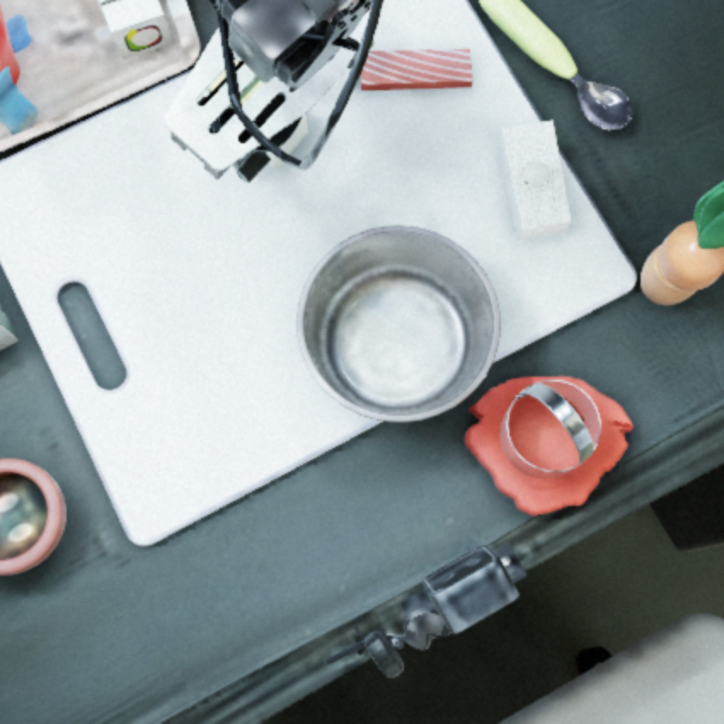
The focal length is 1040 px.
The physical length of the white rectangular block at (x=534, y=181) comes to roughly seventy-four millimetres.
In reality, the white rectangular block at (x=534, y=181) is thirty-six millimetres wide.
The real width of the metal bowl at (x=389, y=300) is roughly one hundred twenty-one millimetres.
